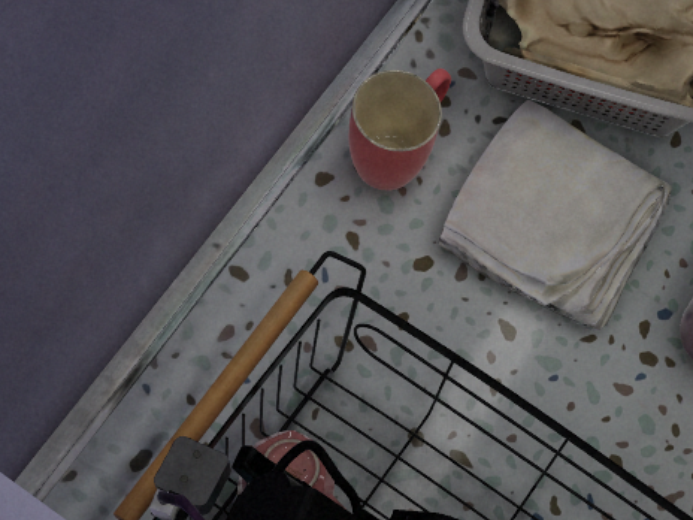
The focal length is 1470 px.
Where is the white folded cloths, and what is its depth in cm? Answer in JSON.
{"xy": [532, 181], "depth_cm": 140.1}
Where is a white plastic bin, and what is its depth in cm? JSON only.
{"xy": [502, 63], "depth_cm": 134.8}
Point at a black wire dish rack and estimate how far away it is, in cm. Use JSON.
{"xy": [251, 348], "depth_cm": 114.4}
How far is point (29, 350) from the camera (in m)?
1.15
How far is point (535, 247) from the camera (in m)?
1.38
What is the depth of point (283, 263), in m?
1.38
